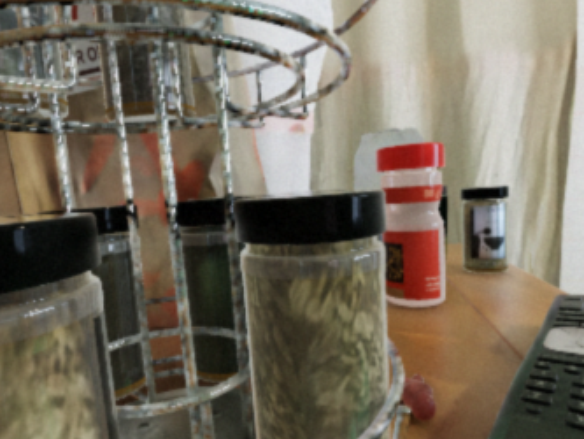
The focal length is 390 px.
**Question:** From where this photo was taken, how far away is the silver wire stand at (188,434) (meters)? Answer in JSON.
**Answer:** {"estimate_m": 0.16}

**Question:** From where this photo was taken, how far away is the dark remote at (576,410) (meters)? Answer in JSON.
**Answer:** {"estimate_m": 0.14}

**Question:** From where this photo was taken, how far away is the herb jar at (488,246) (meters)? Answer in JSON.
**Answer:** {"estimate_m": 0.43}

